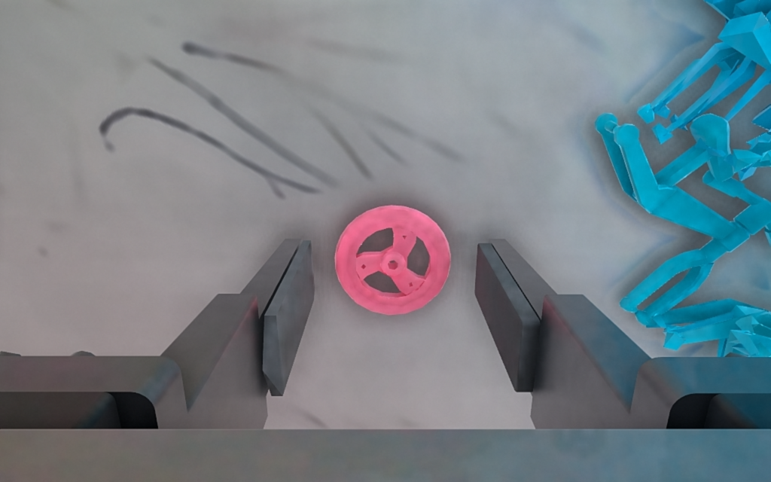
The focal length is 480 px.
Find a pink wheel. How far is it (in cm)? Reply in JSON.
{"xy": [349, 270], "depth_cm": 12.7}
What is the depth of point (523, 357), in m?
0.083
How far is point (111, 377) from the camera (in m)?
0.046
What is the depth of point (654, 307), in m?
0.132
